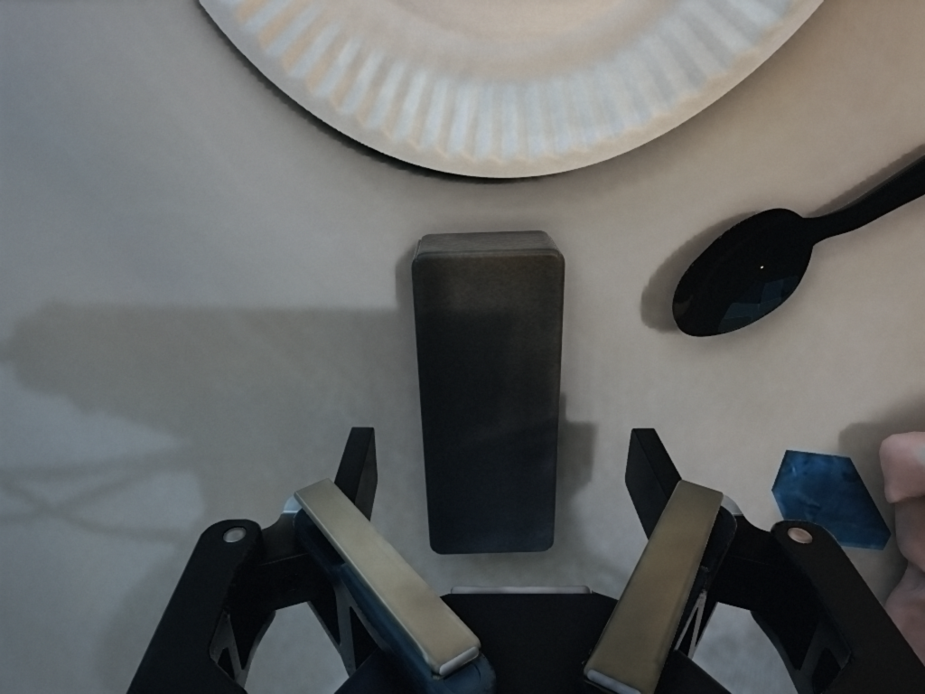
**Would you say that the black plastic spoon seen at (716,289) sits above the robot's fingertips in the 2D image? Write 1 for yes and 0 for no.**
1

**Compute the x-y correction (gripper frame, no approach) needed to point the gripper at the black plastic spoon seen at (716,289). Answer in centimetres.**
8.3 cm to the right, then 3.6 cm up

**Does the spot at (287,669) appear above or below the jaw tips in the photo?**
below

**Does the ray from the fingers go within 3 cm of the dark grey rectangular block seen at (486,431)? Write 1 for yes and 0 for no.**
1

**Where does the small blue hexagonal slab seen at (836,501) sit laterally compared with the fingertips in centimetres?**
15.8 cm to the right

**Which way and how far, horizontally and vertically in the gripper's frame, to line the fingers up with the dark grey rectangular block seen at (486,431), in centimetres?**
0.4 cm to the left, then 1.0 cm down

